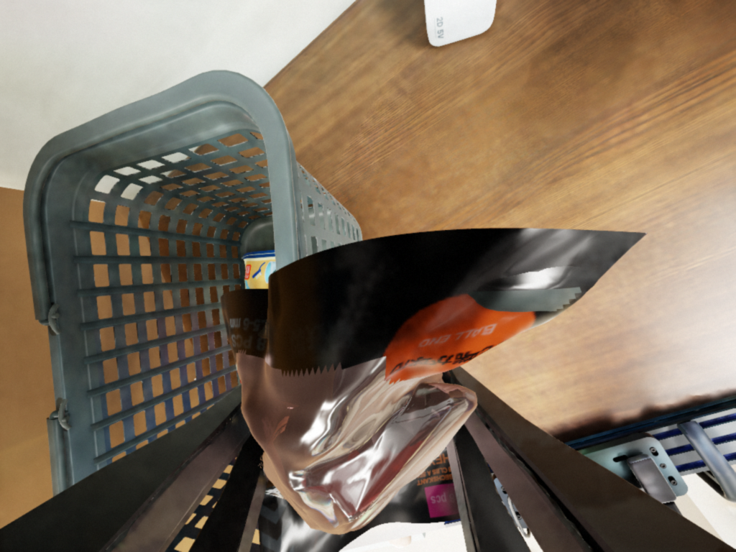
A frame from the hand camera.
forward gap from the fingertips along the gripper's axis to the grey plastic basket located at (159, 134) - 0.186 m.
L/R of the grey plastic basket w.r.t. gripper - Left.
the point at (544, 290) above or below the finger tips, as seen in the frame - Above.
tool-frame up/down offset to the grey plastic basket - Up by 0.084 m.
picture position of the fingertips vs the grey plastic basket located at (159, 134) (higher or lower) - Lower.
